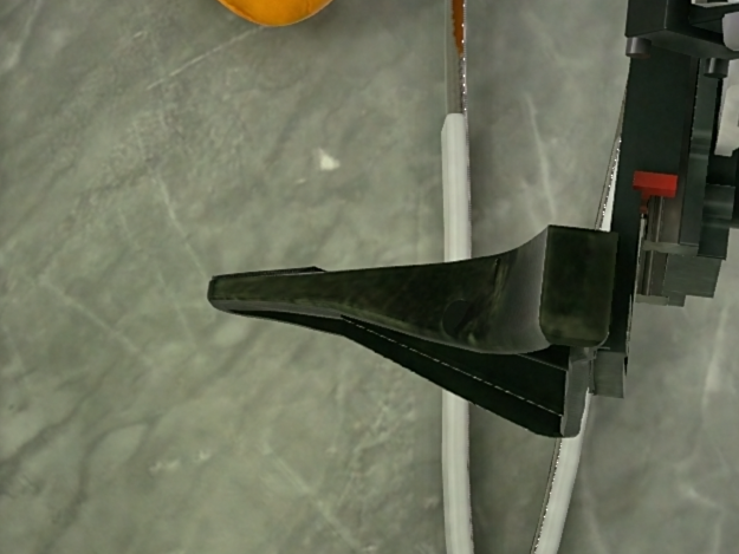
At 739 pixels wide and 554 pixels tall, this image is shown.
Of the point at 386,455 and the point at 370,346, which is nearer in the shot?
the point at 370,346

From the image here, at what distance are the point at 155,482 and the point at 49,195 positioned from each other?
3.00 inches

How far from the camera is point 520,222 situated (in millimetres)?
999

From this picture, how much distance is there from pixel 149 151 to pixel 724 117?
0.293m

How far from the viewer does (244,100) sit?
3.289 ft

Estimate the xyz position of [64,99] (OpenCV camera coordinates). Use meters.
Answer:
(-0.076, -0.044, 1.001)

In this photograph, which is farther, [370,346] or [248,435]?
[248,435]

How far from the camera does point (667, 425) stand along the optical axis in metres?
0.991

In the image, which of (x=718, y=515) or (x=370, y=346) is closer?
(x=370, y=346)

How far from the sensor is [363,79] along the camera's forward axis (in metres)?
1.005

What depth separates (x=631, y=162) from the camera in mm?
740

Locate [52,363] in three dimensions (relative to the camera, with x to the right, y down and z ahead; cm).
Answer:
(-7.7, 2.1, 98.8)

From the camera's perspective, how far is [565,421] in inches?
31.74

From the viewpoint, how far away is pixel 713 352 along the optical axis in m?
0.995

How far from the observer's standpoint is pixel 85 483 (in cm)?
98.3

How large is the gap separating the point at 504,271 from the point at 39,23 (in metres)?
0.274

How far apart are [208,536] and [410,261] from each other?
0.277ft

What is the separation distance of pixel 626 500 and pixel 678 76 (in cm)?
26.1

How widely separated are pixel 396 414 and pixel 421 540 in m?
0.032

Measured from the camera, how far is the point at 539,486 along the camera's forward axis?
3.238 ft

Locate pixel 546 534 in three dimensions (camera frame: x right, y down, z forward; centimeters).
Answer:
(4.2, 6.1, 96.0)
